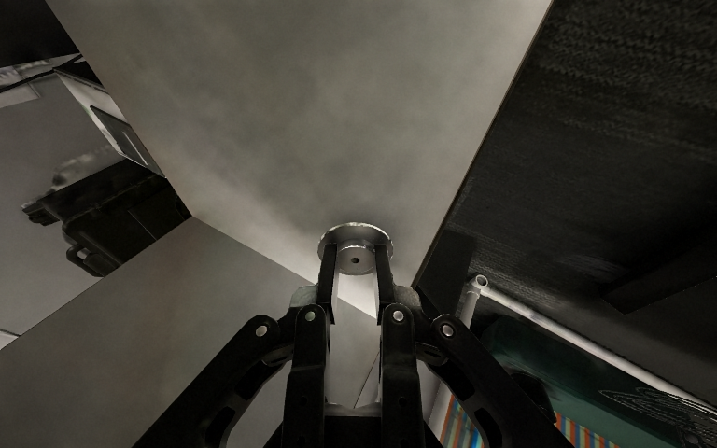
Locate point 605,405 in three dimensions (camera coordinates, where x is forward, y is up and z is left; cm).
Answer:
(70.9, -52.9, -72.0)

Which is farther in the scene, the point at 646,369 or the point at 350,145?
the point at 646,369

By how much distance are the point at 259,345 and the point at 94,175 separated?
119.4 centimetres

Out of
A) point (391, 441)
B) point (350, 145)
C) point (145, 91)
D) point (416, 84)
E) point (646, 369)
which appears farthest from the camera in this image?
point (646, 369)

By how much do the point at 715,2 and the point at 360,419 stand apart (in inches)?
24.24

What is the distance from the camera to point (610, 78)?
1.300 ft

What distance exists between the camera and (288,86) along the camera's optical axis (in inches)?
4.53

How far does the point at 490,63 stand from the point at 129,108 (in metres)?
0.280

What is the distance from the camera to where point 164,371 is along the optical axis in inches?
8.41

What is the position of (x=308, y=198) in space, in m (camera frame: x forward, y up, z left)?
(0.169, 0.018, 0.035)

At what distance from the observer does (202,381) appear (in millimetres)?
81

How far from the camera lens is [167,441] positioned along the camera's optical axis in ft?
0.230

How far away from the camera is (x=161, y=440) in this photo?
70mm

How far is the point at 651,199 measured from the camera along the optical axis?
0.472 meters

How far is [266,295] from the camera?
10.41 inches

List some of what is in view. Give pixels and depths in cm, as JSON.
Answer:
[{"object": "metal pulley", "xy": [356, 260], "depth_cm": 13.9}]

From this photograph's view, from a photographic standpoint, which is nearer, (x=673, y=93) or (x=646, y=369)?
(x=673, y=93)

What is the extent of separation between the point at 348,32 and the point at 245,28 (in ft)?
0.172
